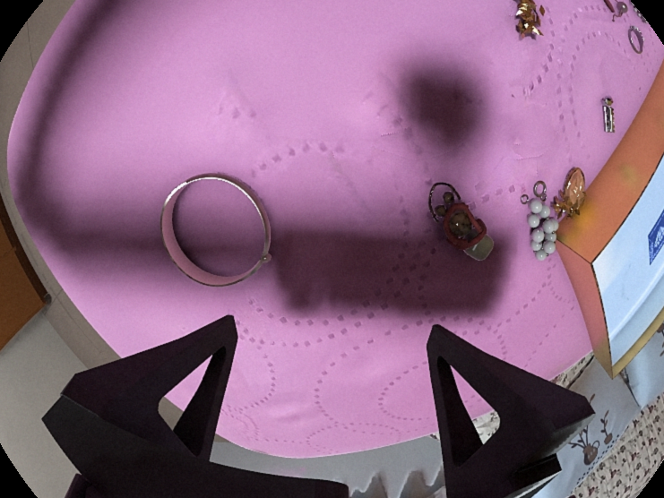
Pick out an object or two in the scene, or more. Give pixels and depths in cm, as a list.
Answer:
- pearl bracelet [550,227]: 11.9 cm
- silver bangle [213,280]: 14.7 cm
- small crystal earring [607,116]: 9.1 cm

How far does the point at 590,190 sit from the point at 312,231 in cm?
18.4

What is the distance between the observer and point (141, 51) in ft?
0.31

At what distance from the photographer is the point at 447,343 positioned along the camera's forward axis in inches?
3.62

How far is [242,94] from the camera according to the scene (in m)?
0.11

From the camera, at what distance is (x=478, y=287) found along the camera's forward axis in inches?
5.95

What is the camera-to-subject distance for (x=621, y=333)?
0.17 m

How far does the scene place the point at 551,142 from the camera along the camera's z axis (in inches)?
4.28

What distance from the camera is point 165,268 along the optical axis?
15.3cm

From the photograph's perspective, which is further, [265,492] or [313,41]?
[313,41]

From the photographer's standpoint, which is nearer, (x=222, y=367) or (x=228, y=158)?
(x=222, y=367)

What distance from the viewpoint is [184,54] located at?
0.320ft

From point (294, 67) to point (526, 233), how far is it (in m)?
0.16

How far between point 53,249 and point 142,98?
18.2 cm

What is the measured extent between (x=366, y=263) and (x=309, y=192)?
50 mm

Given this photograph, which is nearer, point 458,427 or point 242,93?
point 458,427

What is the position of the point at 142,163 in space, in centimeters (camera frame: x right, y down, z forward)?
(-11.1, -5.0, 12.3)

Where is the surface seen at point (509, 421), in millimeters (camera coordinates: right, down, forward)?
(46, 45, 48)
